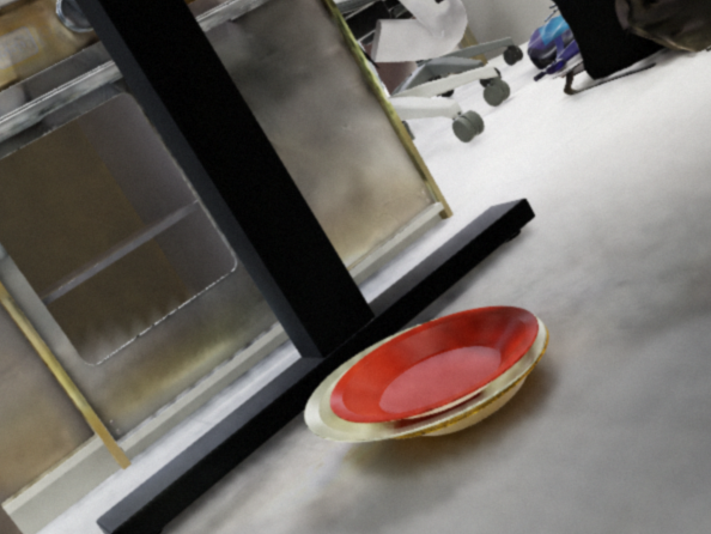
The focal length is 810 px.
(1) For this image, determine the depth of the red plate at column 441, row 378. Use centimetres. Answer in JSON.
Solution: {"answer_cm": 66.1}
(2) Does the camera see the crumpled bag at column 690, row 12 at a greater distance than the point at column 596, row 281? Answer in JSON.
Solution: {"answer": true}
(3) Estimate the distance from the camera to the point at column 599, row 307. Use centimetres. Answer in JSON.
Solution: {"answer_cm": 68.9}
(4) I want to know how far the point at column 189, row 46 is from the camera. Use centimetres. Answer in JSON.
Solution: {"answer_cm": 80.0}
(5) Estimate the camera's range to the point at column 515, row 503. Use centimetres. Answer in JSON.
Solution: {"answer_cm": 49.7}
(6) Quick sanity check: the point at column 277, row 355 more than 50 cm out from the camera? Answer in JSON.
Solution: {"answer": true}
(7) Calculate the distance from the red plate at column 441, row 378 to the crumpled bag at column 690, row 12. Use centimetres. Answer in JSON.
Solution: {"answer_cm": 102.9}
